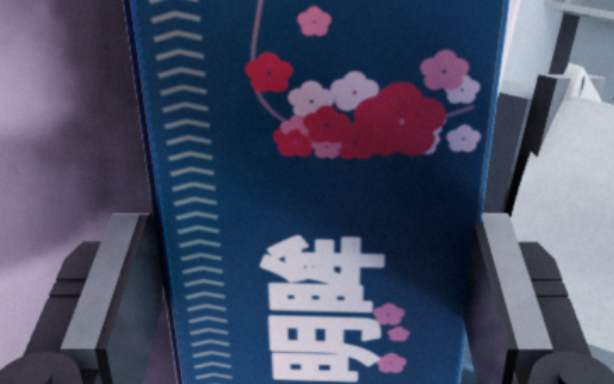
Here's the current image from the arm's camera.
[request] In the actual world, the spot at [485, 110] is how far from the spot at [255, 178]?
[reply] ~1.6 inches
[request] checking depth order, the spot at [255, 178] or the spot at [578, 124] nearer the camera?
[reply] the spot at [255, 178]
[request] Depth estimate for the spot at [485, 110], please.
[reply] ~5.1 inches
[request] Is the spot at [233, 248] nearer to the point the photo was taken from than the spot at [505, 297]? Reply YES or NO.
[reply] NO
[request] How far into the scene is the spot at [425, 226], counting from the camera?
[reply] ~5.7 inches
[request] What's the depth of the spot at [424, 16] in this frame?
[reply] ~4.8 inches
[request] distance the spot at [233, 248] and the spot at [578, 124]
[reply] ~16.3 inches
